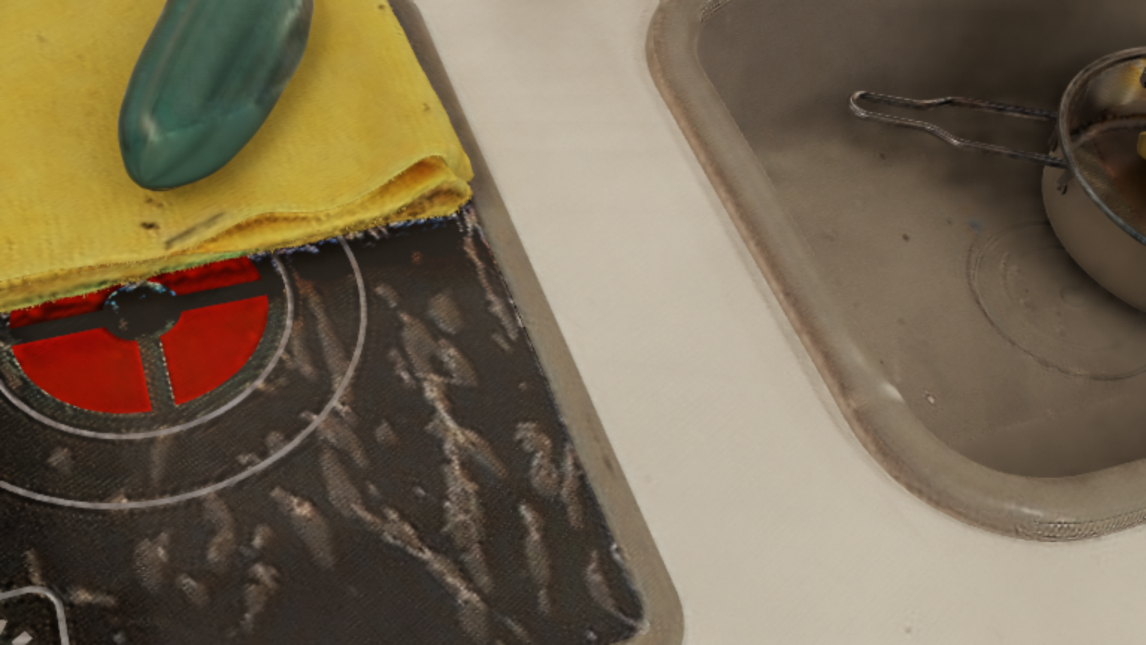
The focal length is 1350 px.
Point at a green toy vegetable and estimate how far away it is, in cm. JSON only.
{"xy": [178, 93], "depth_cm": 27.2}
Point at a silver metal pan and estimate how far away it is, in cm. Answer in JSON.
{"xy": [1107, 126], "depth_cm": 44.0}
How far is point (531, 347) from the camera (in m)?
0.280
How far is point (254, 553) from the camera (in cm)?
24.5
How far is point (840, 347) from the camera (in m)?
0.287
